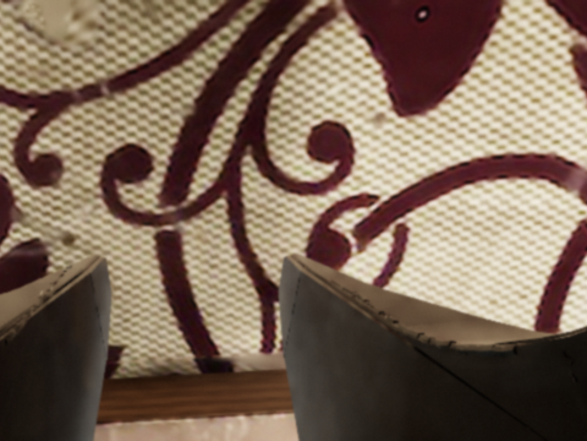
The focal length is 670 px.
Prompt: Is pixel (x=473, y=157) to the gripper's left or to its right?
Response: right

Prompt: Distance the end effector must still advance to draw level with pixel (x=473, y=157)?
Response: about 2.1 inches

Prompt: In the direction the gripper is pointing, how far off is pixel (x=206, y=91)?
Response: about 2.3 inches

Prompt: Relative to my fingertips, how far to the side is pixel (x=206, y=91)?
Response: 0.1 inches right

